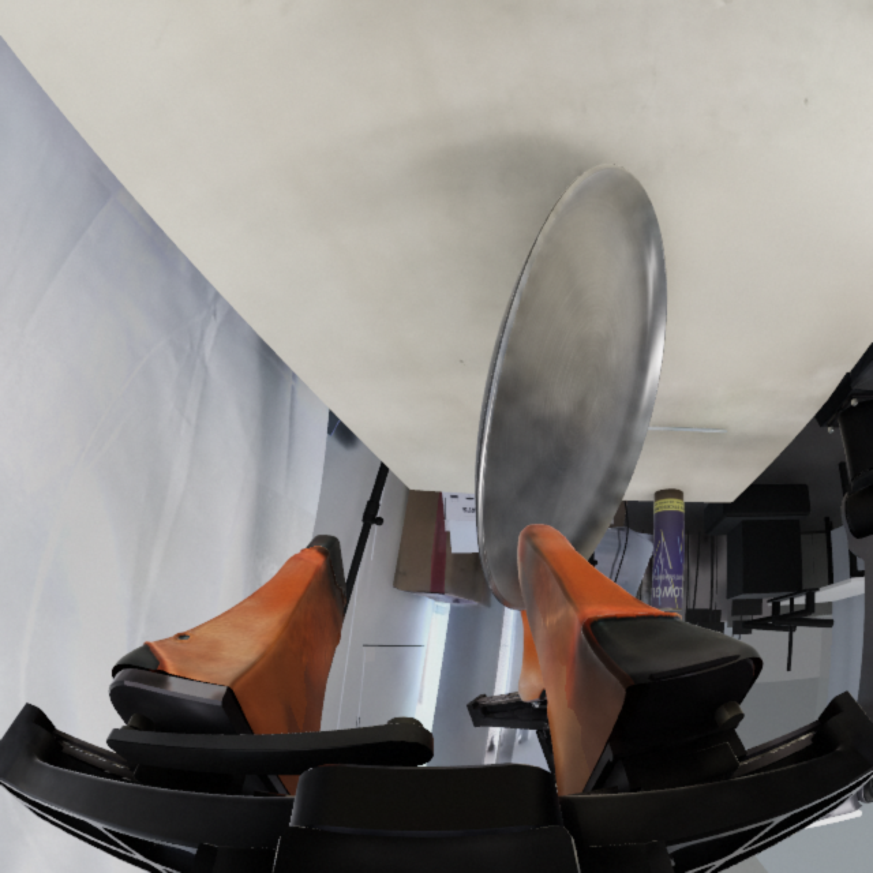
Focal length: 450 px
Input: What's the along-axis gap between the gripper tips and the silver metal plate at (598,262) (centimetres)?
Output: 14.0cm
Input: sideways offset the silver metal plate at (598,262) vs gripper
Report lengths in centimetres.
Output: right: 9.2cm
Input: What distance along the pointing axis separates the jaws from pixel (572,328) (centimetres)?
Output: 11.9cm
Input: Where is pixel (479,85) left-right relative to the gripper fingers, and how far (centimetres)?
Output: right: 2.9cm
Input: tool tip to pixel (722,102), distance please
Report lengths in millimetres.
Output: 294mm
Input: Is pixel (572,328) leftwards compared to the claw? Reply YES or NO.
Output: NO
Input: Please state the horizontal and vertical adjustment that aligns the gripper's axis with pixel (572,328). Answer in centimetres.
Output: right: 7.2cm and up: 5.0cm
